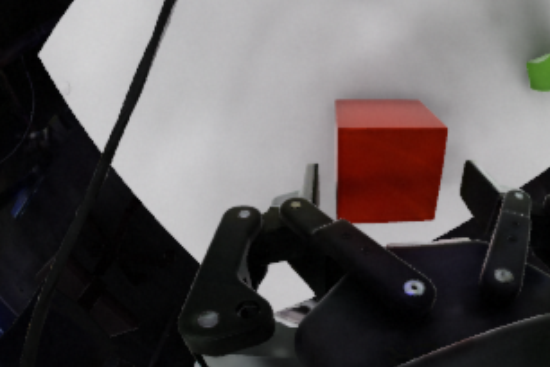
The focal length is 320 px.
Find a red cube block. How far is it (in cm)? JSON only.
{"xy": [398, 134], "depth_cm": 13.7}
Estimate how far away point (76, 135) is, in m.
1.186
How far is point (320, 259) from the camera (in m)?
0.096
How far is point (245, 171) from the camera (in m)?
0.204
